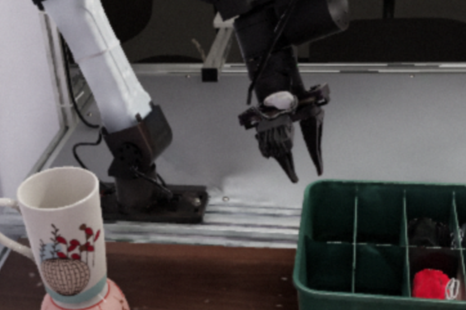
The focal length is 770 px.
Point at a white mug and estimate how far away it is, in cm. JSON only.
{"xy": [68, 254], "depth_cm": 84.4}
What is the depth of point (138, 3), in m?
2.25
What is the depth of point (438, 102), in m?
1.32
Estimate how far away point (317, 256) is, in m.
0.93
